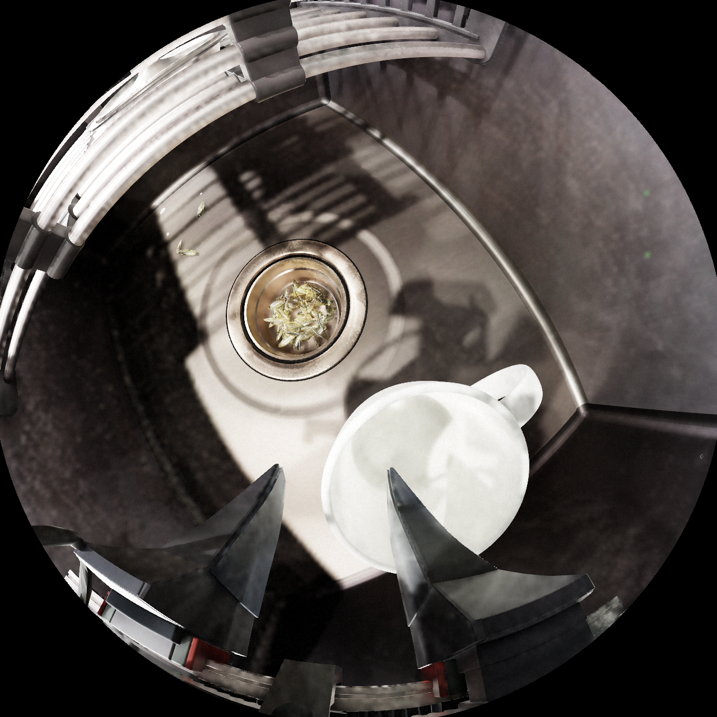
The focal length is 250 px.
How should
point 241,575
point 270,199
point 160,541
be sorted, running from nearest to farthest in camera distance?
point 241,575
point 160,541
point 270,199

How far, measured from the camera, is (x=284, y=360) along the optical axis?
18.7cm

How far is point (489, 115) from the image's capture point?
89 mm

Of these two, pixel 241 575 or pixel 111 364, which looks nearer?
pixel 241 575

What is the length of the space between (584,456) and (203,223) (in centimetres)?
38.9

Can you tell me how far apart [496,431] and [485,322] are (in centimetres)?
10.2

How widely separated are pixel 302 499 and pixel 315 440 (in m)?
0.052

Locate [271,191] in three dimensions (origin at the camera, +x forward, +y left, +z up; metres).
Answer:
(0.190, 0.080, 0.154)

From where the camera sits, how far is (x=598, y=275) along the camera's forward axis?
0.326 ft

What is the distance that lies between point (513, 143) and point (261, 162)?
0.229 m

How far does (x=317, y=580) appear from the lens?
0.164 metres

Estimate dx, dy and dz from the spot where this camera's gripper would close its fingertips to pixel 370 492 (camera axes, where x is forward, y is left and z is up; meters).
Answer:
(0.053, -0.018, -0.037)

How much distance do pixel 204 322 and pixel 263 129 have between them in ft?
0.782

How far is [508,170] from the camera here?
112mm

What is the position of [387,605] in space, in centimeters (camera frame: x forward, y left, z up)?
(12.0, -2.1, -17.7)

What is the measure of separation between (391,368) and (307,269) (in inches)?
4.37

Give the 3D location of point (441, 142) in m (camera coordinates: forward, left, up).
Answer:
(0.141, -0.065, 0.170)

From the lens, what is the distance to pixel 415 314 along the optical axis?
18.0 centimetres

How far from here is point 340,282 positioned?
7.45 inches

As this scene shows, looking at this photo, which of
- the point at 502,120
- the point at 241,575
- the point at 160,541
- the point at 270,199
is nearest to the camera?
the point at 241,575

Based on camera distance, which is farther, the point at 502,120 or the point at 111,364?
the point at 111,364

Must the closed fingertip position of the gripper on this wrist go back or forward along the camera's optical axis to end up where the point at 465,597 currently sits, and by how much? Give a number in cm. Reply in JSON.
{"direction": "back", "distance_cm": 6.7}

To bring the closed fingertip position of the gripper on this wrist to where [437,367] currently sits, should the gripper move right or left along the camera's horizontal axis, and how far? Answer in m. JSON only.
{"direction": "right", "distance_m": 0.067}

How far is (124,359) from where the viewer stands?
0.590ft

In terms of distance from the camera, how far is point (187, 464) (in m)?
0.174

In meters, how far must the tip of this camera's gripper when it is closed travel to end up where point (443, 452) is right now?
0.101

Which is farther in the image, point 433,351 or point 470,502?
point 433,351
